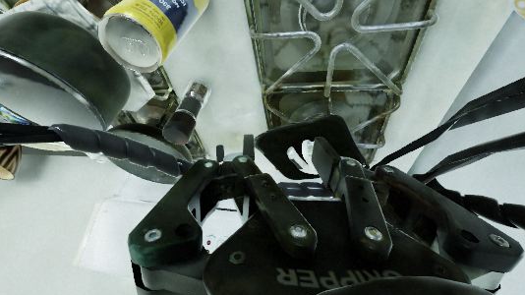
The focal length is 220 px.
Input: Question for the scene: gripper goes 100 mm ahead in its facing direction — is the spice mill at pixel column 176, row 123 still beyond it?
A. Yes
B. No
Output: A
Input: State the distance between the gripper fingertips and the can at pixel column 166, row 1.
A. 283 mm
B. 166 mm
Output: B
Input: From the fingertips, how far forward (along the gripper axis) is the cookware at pixel column 44, row 99?
A. 104 mm
B. 50 mm
Output: A
Input: How far must I push the gripper forward so the fingertips line up with the black pot at pixel column 44, row 31?
A. 117 mm
B. 72 mm
Output: A
Input: Quick check: the spot at column 451, row 100 or the spot at column 243, row 111, which is closer to the claw?
A. the spot at column 243, row 111
B. the spot at column 451, row 100
Output: A
Input: To aim at the black pot at pixel column 44, row 31, where should the TCP go, across and up or down?
A. left by 249 mm; down by 86 mm
B. right by 249 mm; up by 86 mm
C. left by 249 mm; up by 86 mm
D. right by 249 mm; down by 86 mm
Output: C
Input: Could you work out how far sideways the hand has to go to line up with the spice mill at pixel column 176, row 123?
A. right by 126 mm
B. left by 126 mm
Output: B
